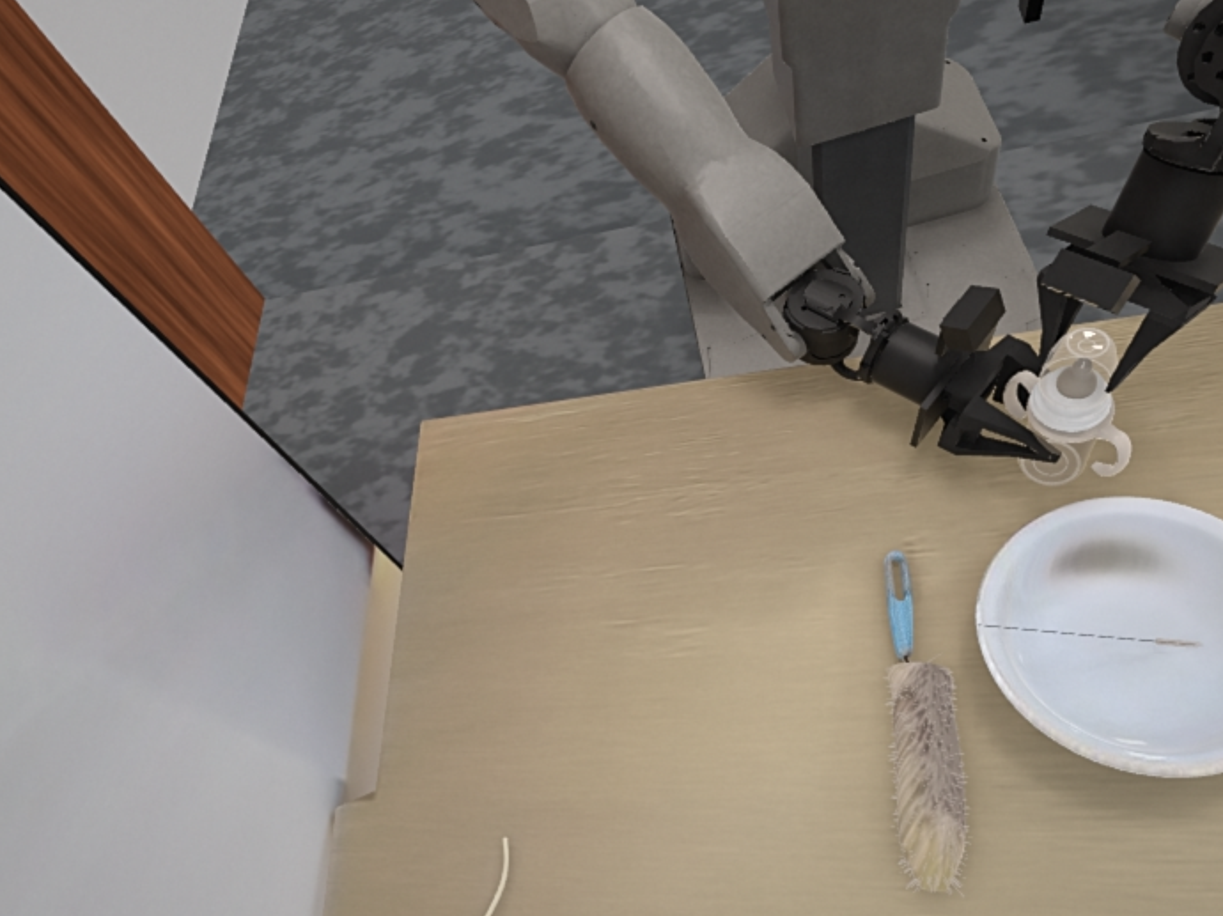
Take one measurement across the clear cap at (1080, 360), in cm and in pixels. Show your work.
Real size ≈ 5.8 cm
Edges: (1068, 408), (1090, 327)
Size in pixels = √((1090 - 1068)² + (408 - 327)²) = 84 px
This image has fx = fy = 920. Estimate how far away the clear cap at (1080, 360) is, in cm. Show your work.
Distance = focal length × real size / size in pixels = 920 × 5.8 / 84 = 63.5 cm
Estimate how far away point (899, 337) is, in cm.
76.3
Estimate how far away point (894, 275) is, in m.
1.355
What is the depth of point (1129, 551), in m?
0.691
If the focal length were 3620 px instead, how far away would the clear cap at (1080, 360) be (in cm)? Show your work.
Distance = focal length × real size / size in pixels = 3620 × 5.8 / 84 = 250.0 cm
